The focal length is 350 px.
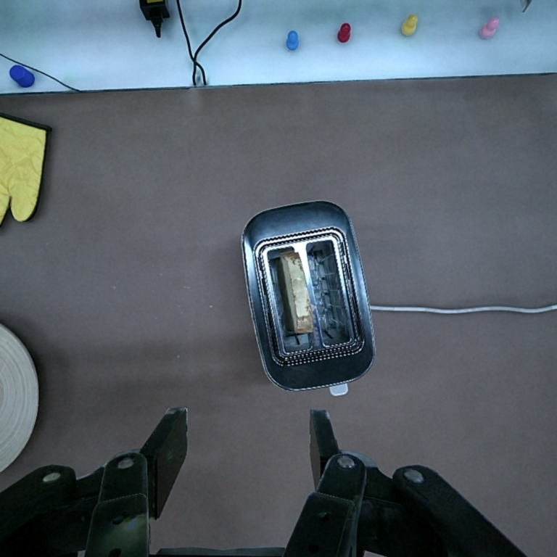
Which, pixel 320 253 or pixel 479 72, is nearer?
pixel 320 253

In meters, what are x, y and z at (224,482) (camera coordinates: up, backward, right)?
(-0.371, -0.639, -0.098)

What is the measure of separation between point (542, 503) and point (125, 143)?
39.70 inches

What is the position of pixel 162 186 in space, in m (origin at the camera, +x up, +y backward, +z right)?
(0.170, -0.653, -0.215)

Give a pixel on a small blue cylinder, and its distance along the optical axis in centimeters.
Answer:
(24, 75), 64.8 centimeters

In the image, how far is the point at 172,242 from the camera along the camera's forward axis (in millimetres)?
651

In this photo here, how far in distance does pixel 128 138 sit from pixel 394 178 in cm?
50.2

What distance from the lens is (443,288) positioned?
2.124 ft

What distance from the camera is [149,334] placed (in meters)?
0.646

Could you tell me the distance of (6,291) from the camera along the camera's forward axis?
0.649 m

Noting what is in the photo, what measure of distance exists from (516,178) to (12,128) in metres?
0.926

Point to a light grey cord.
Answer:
(494, 307)

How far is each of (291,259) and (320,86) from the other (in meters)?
0.396

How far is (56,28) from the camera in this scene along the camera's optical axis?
0.672 m

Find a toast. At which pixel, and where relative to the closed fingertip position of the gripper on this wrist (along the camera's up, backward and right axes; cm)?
(299, 314), offset (2.3, -27.5, 3.8)

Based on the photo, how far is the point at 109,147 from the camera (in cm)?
65.5

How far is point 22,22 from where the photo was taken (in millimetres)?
673

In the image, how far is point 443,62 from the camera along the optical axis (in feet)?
2.195
